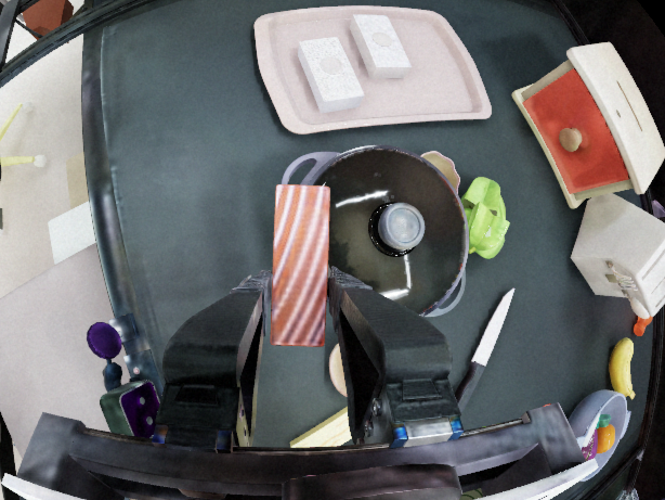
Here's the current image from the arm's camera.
Q1. From this vantage point, how far off is the yellow banana at (622, 353)? Measure in inches. No need to be exact.
A1. 9 inches.

Q2. To pick up the salmon slice at (300, 243), how wide is it across? Measure in inches. No need to be exact.
A2. 1 inch.

Q3. What is the length of the salmon slice at (300, 243) at its widest or tallest, whichever is longer? Measure in inches. No need to be exact.
A3. 3 inches.

Q4. Given the white block at (369, 36) and the salmon slice at (300, 243), return the one closer to the camera.
A4. The salmon slice.

